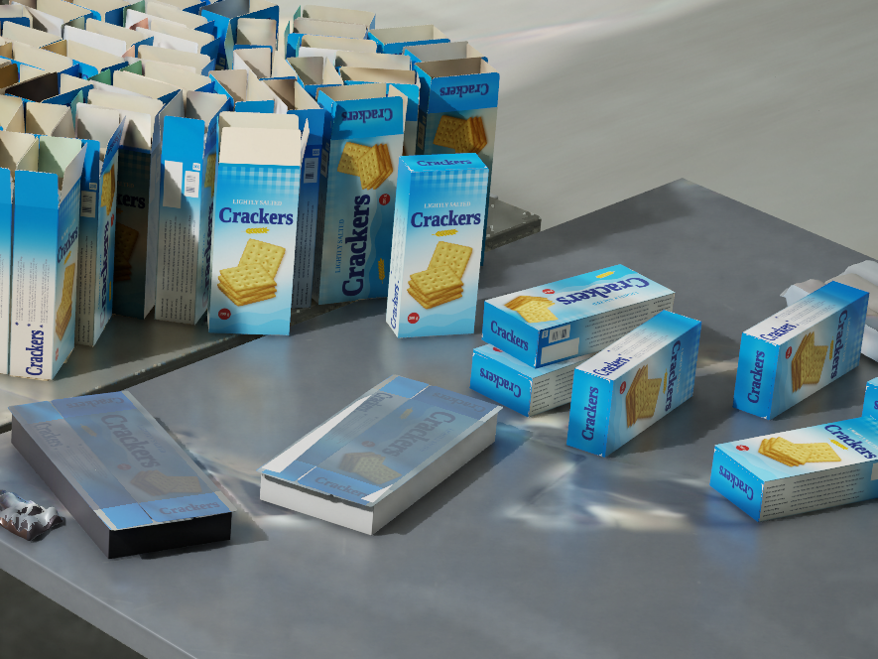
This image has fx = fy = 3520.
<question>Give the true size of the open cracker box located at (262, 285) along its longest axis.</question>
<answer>1.0 feet</answer>
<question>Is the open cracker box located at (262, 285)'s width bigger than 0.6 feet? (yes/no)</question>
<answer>No</answer>
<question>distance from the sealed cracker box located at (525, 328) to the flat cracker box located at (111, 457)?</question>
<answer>2.0 feet</answer>
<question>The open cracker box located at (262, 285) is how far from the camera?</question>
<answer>15.7 feet</answer>
